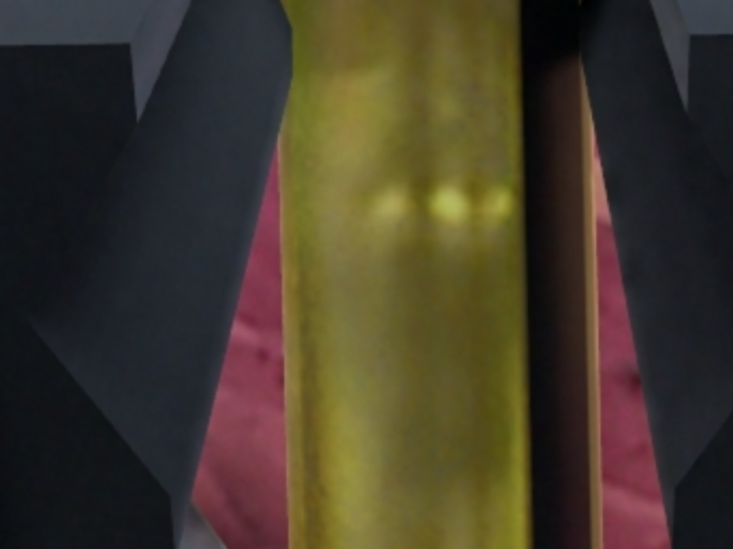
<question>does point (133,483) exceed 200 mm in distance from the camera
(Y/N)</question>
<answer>N</answer>
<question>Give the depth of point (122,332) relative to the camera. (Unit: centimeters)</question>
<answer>approx. 7.7 cm</answer>
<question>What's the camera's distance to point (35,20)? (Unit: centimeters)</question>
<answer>approx. 6.9 cm</answer>
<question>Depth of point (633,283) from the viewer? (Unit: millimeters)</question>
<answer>approx. 89 mm</answer>
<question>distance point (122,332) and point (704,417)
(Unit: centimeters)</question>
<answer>approx. 2.2 cm</answer>
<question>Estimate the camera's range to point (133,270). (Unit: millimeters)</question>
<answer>approx. 81 mm</answer>
